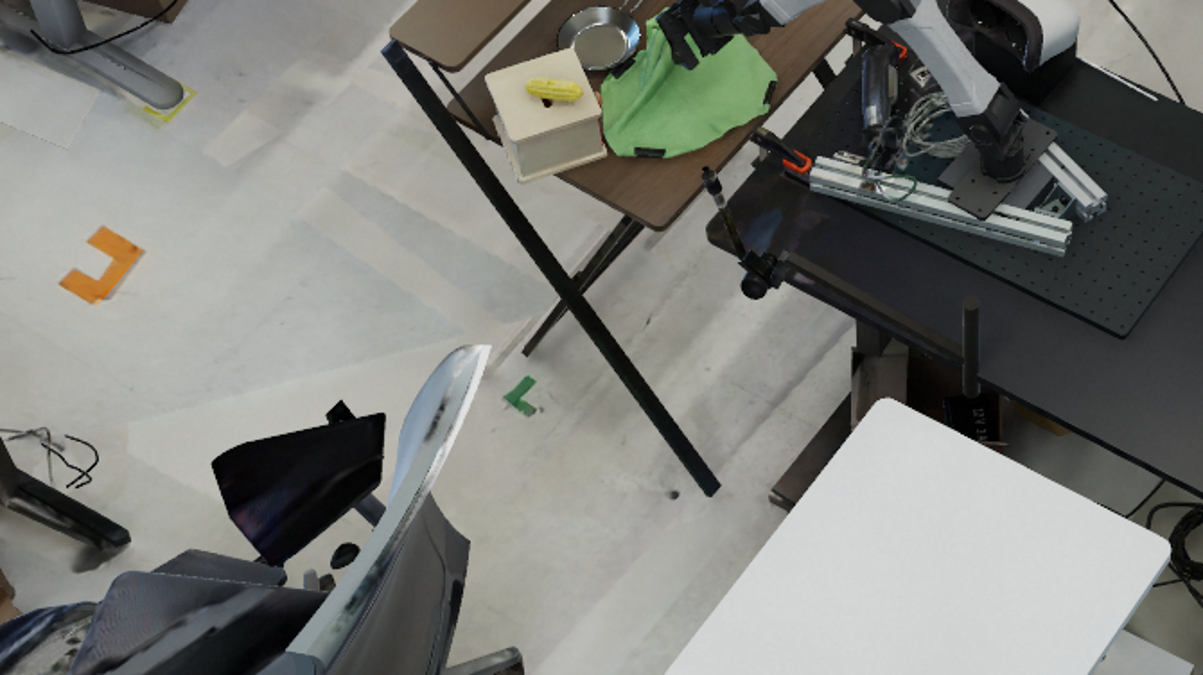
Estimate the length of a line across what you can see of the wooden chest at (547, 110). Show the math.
Physical size ≈ 17.9 cm
Endpoints: (531, 61), (567, 168)
Size in pixels = sqrt((567 - 531)^2 + (168 - 61)^2) = 113 px
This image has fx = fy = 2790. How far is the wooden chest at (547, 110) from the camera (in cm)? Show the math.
Depth = focal length * physical size / size in pixels = 2790 * 17.9 / 113 = 442.0 cm
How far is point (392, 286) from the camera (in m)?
5.21
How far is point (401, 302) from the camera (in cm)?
518.5
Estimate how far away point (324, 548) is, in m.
4.87
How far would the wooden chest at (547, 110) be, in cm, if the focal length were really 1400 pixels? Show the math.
Depth = focal length * physical size / size in pixels = 1400 * 17.9 / 113 = 221.8 cm
